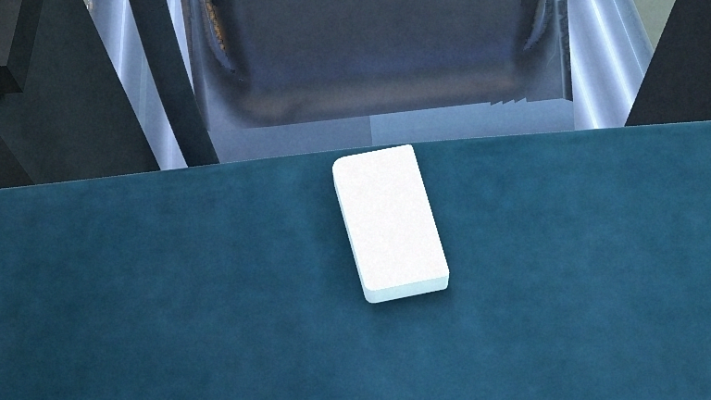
I want to know how far the white eraser block at pixel <384, 192> is from the camera. Roughly is fine. Spell it out.
Answer: twenty-nine centimetres
Please tell me the depth of the surface at <33, 396> as seen from the camera. Roughly is fine. Spell it out.
Answer: twenty-six centimetres
What is the depth value of the surface at <506, 193>? Roughly is fine. Spell it out.
Answer: thirty centimetres
Looking at this photo, what's the depth of the surface at <544, 151>? Roughly is fine. Spell it out.
Answer: thirty-one centimetres
Camera distance of the surface at <471, 149>? Roughly is fine. Spell it out.
Answer: thirty-one centimetres
